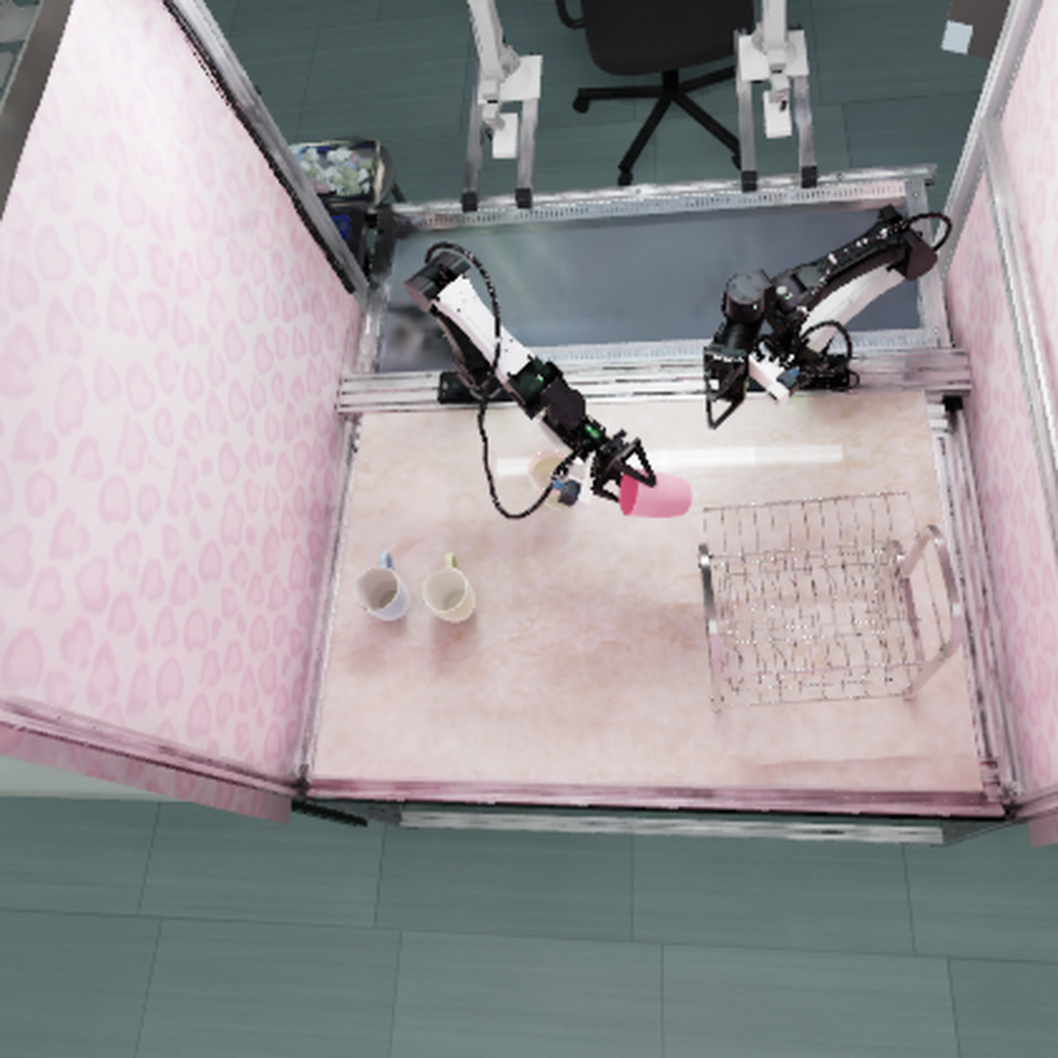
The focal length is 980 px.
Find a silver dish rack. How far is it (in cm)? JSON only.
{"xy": [903, 564], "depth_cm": 155.0}
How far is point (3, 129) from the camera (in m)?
1.221
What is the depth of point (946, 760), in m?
1.554
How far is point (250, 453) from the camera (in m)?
1.680
